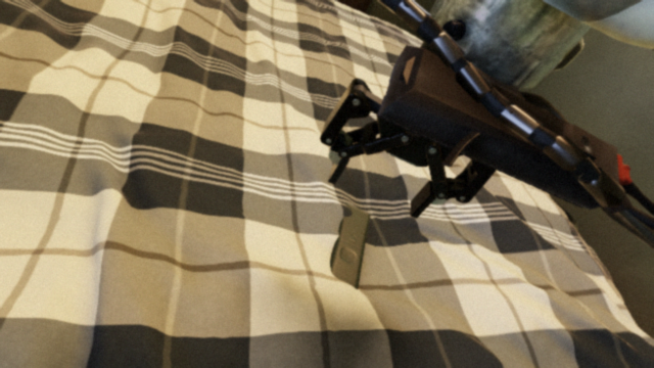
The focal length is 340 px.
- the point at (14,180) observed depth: 37.6 cm
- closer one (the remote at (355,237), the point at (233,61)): the remote at (355,237)
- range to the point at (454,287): 50.1 cm
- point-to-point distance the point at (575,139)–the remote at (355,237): 35.8 cm
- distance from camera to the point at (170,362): 30.0 cm
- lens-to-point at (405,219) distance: 58.9 cm
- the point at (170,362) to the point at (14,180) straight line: 27.4 cm
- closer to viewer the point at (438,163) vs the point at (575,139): the point at (575,139)
